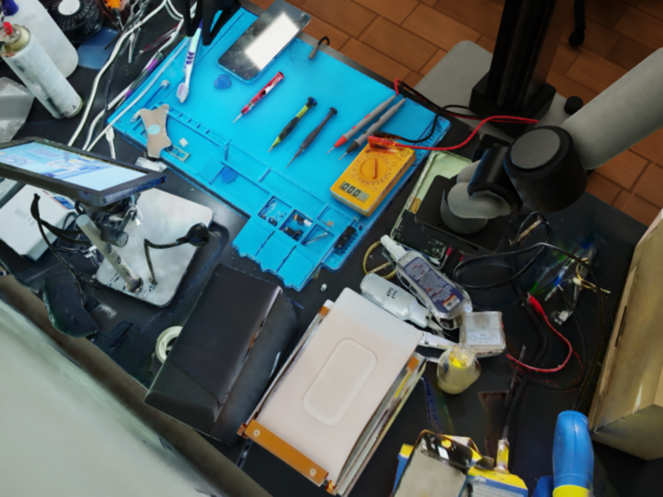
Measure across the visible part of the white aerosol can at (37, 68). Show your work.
Real size: about 5.1 cm
Endpoints: (22, 80), (51, 59)
Size in the image = sqrt((51 - 22)^2 + (80 - 59)^2) = 36 px
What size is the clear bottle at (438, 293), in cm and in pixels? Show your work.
Real size: about 11.2 cm
Endpoints: (402, 257), (462, 317)
Size in the image = sqrt((462 - 402)^2 + (317 - 257)^2) = 85 px
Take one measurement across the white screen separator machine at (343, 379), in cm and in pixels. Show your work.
Real size: about 21.0 cm
Endpoints: (290, 466), (386, 310)
Size in the image = sqrt((386 - 290)^2 + (466 - 310)^2) = 183 px
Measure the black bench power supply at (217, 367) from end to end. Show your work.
Real size: about 17.8 cm
Endpoints: (187, 425), (264, 279)
Size in the image = sqrt((264 - 187)^2 + (425 - 279)^2) = 165 px
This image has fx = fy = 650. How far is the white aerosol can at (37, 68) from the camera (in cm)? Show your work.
Distance from the camera = focal length * real size / size in the image = 650 * 5.1 / 36 = 92.1 cm
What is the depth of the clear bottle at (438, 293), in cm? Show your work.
Distance from the camera = focal length * real size / size in the image = 650 * 11.2 / 85 = 85.6 cm
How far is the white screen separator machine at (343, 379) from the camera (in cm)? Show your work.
Distance from the camera = focal length * real size / size in the image = 650 * 21.0 / 183 = 74.6 cm
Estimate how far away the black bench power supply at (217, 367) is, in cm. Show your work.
Distance from the camera = focal length * real size / size in the image = 650 * 17.8 / 165 = 70.1 cm
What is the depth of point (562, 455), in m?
0.681
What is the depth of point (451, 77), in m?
1.656
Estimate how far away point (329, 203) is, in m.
0.933
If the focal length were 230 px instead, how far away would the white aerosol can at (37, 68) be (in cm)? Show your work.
Distance from the camera = focal length * real size / size in the image = 230 * 5.1 / 36 = 32.6 cm
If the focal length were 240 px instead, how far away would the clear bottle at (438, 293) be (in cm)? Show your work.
Distance from the camera = focal length * real size / size in the image = 240 * 11.2 / 85 = 31.6 cm
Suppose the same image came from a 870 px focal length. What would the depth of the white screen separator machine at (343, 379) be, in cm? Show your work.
Distance from the camera = focal length * real size / size in the image = 870 * 21.0 / 183 = 99.8 cm
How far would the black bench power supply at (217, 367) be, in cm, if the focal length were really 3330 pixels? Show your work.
Distance from the camera = focal length * real size / size in the image = 3330 * 17.8 / 165 = 359.2 cm
